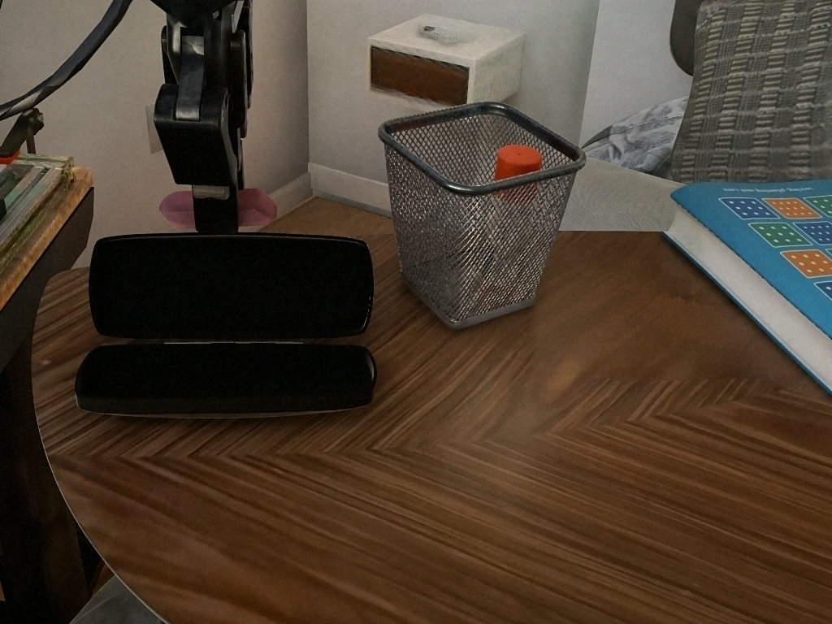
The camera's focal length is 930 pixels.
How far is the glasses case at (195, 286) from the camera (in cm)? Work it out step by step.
Physical size ≈ 16.2 cm
Edge pixels: (88, 286), (374, 286)
Size in pixels = 374 - 88 = 286 px
Depth = focal length × physical size / size in pixels = 930 × 16.2 / 286 = 52.7 cm
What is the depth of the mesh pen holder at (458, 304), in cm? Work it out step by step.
Physical size ≈ 13.7 cm
Edge pixels: (475, 102), (508, 312)
Size in pixels = √((508 - 475)² + (312 - 102)²) = 213 px
Depth = focal length × physical size / size in pixels = 930 × 13.7 / 213 = 59.8 cm
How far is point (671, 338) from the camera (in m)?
0.59
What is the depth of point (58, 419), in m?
0.49
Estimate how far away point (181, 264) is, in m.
0.54
